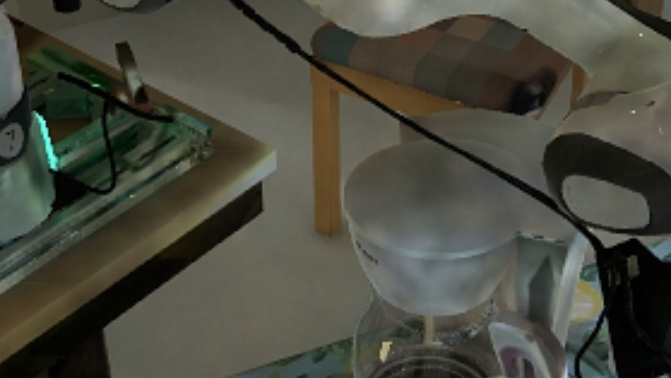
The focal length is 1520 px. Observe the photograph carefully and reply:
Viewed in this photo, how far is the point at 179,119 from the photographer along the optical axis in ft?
5.71

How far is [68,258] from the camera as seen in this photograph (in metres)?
1.60

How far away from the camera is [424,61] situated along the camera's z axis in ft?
8.50

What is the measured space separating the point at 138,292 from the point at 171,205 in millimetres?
102

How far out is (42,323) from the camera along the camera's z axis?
1.55 m

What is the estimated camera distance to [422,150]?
1340mm

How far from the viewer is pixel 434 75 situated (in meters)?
2.57

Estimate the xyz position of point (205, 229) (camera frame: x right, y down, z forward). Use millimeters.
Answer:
(-147, 46, 1721)

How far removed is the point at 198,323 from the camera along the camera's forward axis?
2.73 meters

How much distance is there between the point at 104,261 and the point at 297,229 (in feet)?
4.44

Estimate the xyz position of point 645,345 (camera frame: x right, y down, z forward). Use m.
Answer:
(0.225, 0.113, 1.096)

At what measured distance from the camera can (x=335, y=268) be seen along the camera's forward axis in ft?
9.36

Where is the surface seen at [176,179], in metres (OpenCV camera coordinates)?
(-0.178, -0.011, 1.712)

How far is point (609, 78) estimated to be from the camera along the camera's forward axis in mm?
1119
